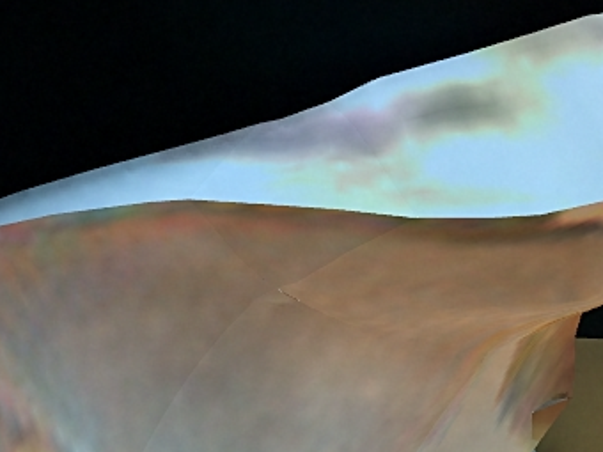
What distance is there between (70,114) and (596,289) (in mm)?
93

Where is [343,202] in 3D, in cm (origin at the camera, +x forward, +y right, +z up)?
(21.2, 0.6, 0.3)

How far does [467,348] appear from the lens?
251 millimetres

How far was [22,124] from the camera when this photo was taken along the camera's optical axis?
0.25 metres

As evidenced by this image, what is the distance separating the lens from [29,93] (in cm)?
24.8

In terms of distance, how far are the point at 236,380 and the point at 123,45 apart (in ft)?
0.19

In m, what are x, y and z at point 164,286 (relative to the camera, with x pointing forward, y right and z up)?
(0.233, -0.021, -0.009)

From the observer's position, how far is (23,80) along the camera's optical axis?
0.808 feet

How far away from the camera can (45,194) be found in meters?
0.25

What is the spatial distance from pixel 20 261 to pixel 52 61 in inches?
1.30

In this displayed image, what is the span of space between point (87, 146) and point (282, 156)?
46 millimetres

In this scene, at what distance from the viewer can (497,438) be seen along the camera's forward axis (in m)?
0.29

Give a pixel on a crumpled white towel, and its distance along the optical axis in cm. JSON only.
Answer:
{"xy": [128, 360], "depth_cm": 23.9}

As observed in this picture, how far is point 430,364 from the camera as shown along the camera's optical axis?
0.25 m

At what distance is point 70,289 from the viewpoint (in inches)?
9.45
